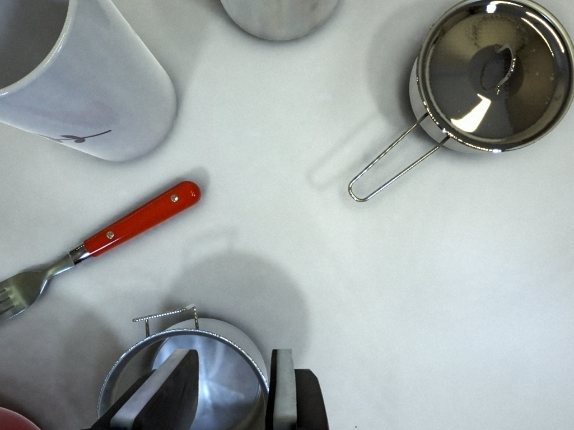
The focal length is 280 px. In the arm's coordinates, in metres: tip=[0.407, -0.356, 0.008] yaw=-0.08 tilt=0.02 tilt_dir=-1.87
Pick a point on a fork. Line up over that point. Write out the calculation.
Fork: at (17, 285)
Where the gripper would land: (261, 294)
Offset right in the picture ≈ -0.173 m
Offset up in the picture ≈ 0.007 m
Picture right, in the arm's axes = (cos(yaw), sin(yaw)) = (cos(-0.08), sin(-0.08)) = (0.997, -0.080)
Picture up, in the arm's axes = (-sin(yaw), cos(yaw)) = (0.080, 0.997)
Move = offset right * picture right + offset up * picture up = -0.173 * (0.997, -0.080) + 0.007 * (0.080, 0.997) = (-0.172, 0.021) m
Target = tip + move = (0.407, -0.356) + (-0.172, 0.021) = (0.235, -0.335) m
Length of the move = sqrt((-0.172)^2 + 0.021^2) = 0.173 m
Lined up before the move (within 0.02 m)? 0.173 >= 0.02, so no
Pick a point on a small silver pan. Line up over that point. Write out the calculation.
Small silver pan: at (416, 109)
Where the gripper would land: (261, 294)
Offset right in the picture ≈ 0.107 m
Offset up in the picture ≈ 0.129 m
Picture right, in the arm's axes = (cos(yaw), sin(yaw)) = (cos(-0.08), sin(-0.08)) = (0.997, -0.080)
Picture up, in the arm's axes = (-sin(yaw), cos(yaw)) = (0.080, 0.997)
Move = offset right * picture right + offset up * picture up = 0.107 * (0.997, -0.080) + 0.129 * (0.080, 0.997) = (0.117, 0.120) m
Target = tip + move = (0.407, -0.356) + (0.117, 0.120) = (0.524, -0.236) m
Length of the move = sqrt(0.117^2 + 0.120^2) = 0.168 m
Lined up before the move (within 0.02 m)? 0.168 >= 0.02, so no
